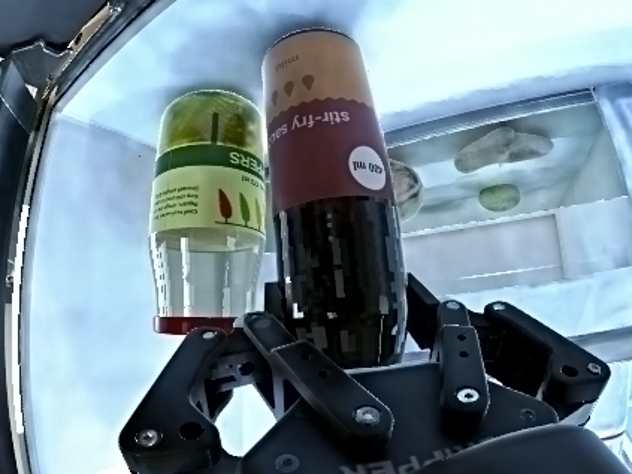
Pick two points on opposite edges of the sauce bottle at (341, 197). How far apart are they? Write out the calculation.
Physical span ≈ 5.4 cm
Endpoints: (272, 206), (394, 191)
Span in the image = √((394 − 272)² + (206 − 191)²) = 123 px
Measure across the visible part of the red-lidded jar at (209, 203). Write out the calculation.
Physical span ≈ 7.1 cm
Endpoints: (150, 203), (265, 203)
Span in the image = 265 − 150 = 115 px
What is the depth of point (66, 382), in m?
0.20
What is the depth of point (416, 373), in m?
0.09
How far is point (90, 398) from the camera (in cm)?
20.8
